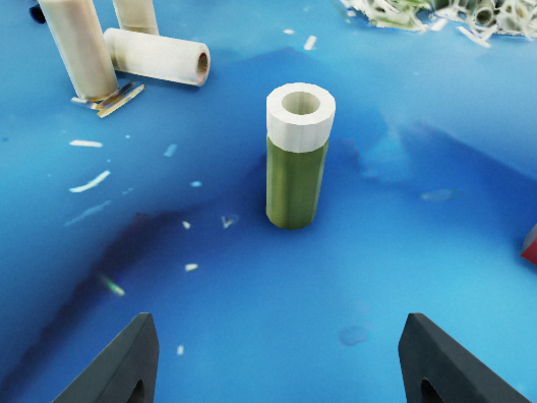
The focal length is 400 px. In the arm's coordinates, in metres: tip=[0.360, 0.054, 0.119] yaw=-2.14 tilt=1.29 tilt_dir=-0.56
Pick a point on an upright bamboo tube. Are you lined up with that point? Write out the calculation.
Upright bamboo tube: at (66, 16)
Spot straight below the gripper: (273, 400)
Offset right in the image: about -0.111 m
Offset up in the image: about 0.188 m
Image right, in the arm's axes = (cos(yaw), sin(yaw)) = (cos(-2.14), sin(-2.14)) = (-0.539, -0.842)
Image up, in the arm's axes = (-sin(yaw), cos(yaw)) = (0.842, -0.539)
Move = offset right * image right + offset up * image up = -0.111 * (-0.539, -0.842) + 0.188 * (0.842, -0.539) = (0.218, -0.008) m
New position = tip + move = (0.360, 0.054) + (0.218, -0.008) = (0.578, 0.046) m
Distance to move = sqrt(0.218^2 + (-0.008)^2) = 0.218 m
Lined up (within 0.02 m)? 0.218 >= 0.02, so no
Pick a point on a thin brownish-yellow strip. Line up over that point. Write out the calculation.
Thin brownish-yellow strip: at (106, 108)
Spot straight below the gripper: (273, 400)
Offset right in the image: about -0.102 m
Offset up in the image: about 0.177 m
Image right, in the arm's axes = (cos(yaw), sin(yaw)) = (cos(-2.14), sin(-2.14)) = (-0.539, -0.842)
Image up, in the arm's axes = (-sin(yaw), cos(yaw)) = (0.842, -0.539)
Move = offset right * image right + offset up * image up = -0.102 * (-0.539, -0.842) + 0.177 * (0.842, -0.539) = (0.204, -0.010) m
New position = tip + move = (0.360, 0.054) + (0.204, -0.010) = (0.564, 0.044) m
Distance to move = sqrt(0.204^2 + (-0.010)^2) = 0.204 m
Lined up to begin with (within 0.02 m)? 0.204 >= 0.02, so no
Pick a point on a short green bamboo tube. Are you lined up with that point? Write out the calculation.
Short green bamboo tube: at (290, 106)
Spot straight below the gripper: (273, 400)
Offset right in the image: about 0.008 m
Offset up in the image: about 0.101 m
Image right, in the arm's axes = (cos(yaw), sin(yaw)) = (cos(-2.14), sin(-2.14)) = (-0.539, -0.842)
Image up, in the arm's axes = (-sin(yaw), cos(yaw)) = (0.842, -0.539)
Move = offset right * image right + offset up * image up = 0.008 * (-0.539, -0.842) + 0.101 * (0.842, -0.539) = (0.081, -0.061) m
New position = tip + move = (0.360, 0.054) + (0.081, -0.061) = (0.441, -0.007) m
Distance to move = sqrt(0.081^2 + (-0.061)^2) = 0.101 m
Lined up (within 0.02 m)? 0.101 >= 0.02, so no
